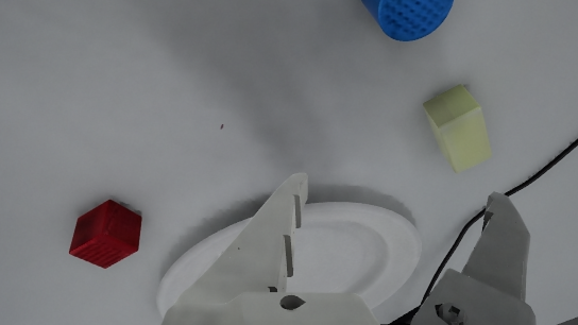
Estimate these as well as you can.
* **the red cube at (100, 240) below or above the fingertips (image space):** Below.
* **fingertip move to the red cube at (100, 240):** Left 4.1 in, down 1.5 in, forward 0.3 in.
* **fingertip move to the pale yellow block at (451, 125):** Right 1.9 in, up 0.1 in, forward 1.4 in.
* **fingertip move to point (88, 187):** Left 4.4 in, down 0.8 in, forward 0.9 in.
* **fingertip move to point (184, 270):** Left 3.2 in, down 3.3 in, forward 1.2 in.
